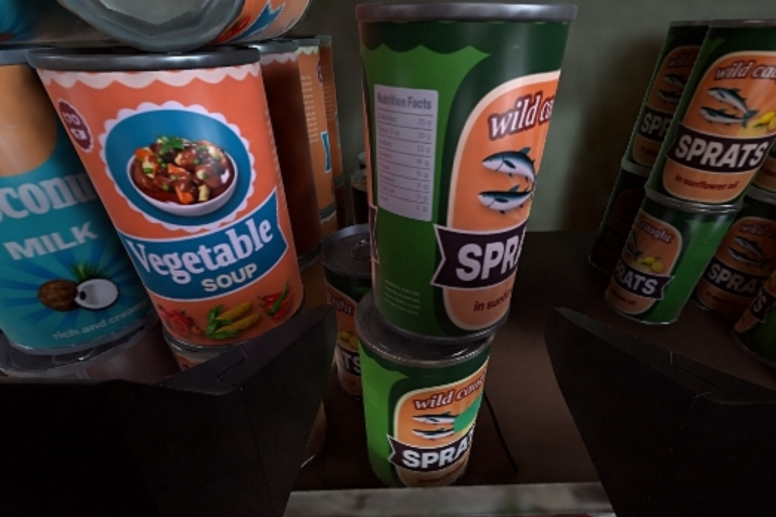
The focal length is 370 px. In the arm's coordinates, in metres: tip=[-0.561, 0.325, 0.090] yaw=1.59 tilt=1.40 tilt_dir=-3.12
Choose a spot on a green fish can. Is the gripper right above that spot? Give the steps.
Green fish can: pixel (442, 281)
Spot straight below the gripper: (437, 363)
Error right in the image ≈ 0.000 m
Error up in the image ≈ 0.008 m
Image right, in the arm's axes = (cos(yaw), sin(yaw)) = (cos(1.59), sin(1.59)) = (-0.019, 1.000)
Image up, in the arm's axes = (-sin(yaw), cos(yaw)) = (-1.000, -0.019)
Move = error right × image right + error up × image up = 0.000 × (-0.019, 1.000) + 0.008 × (-1.000, -0.019) = (-0.008, 0.000) m
New position = tip + move = (-0.561, 0.325) + (-0.008, 0.000) = (-0.569, 0.325) m
Length of the move = √((-0.008)² + 0.000²) = 0.008 m
Lined up (within 0.02 m)? 0.008 < 0.02, so yes
